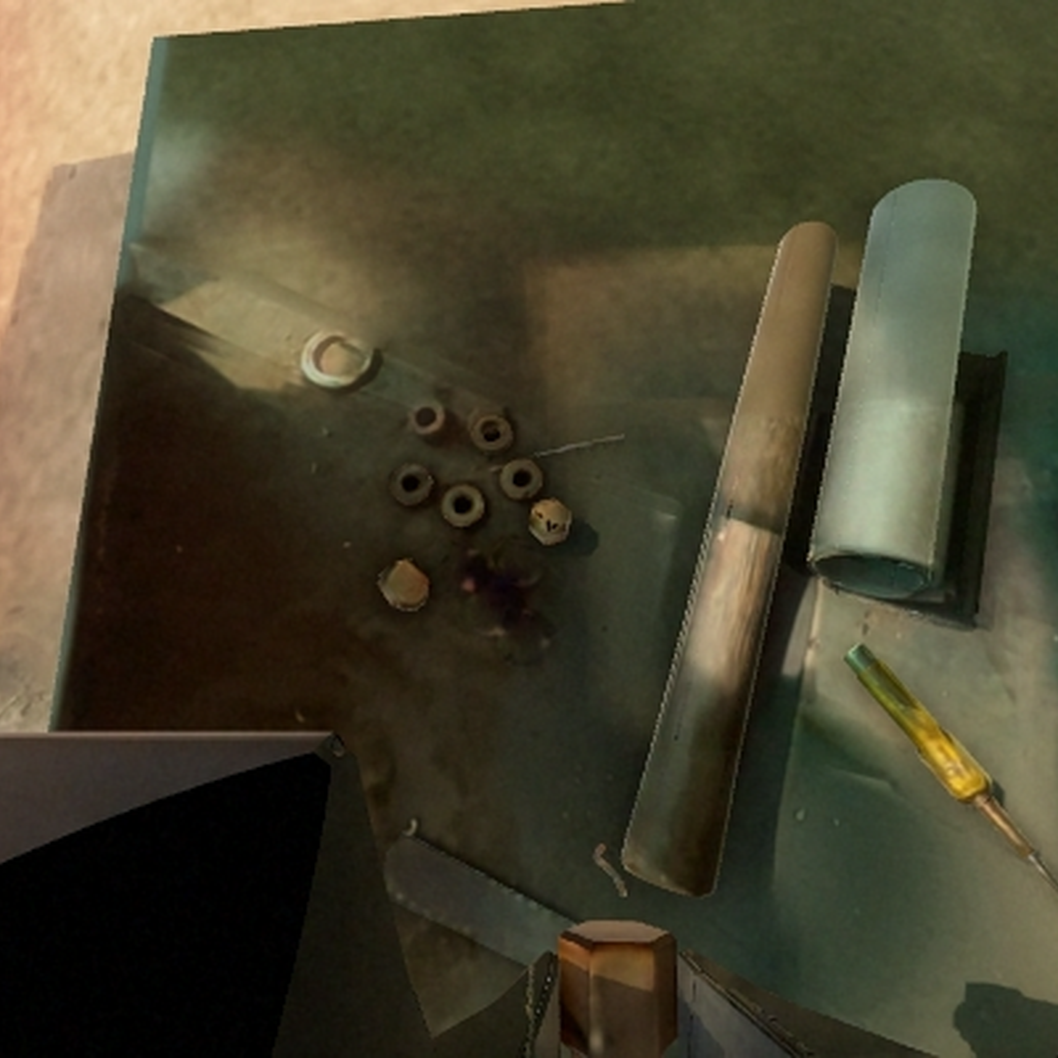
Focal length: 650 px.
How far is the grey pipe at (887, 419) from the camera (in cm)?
30.6
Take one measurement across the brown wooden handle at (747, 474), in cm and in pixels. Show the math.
Actual size ≈ 29.7 cm
Edges: (665, 888), (797, 225)
Size in pixels = √((797 - 665)² + (888 - 225)²) = 676 px
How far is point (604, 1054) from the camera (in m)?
0.093
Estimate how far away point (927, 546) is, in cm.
25.3
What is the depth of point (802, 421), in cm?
28.7
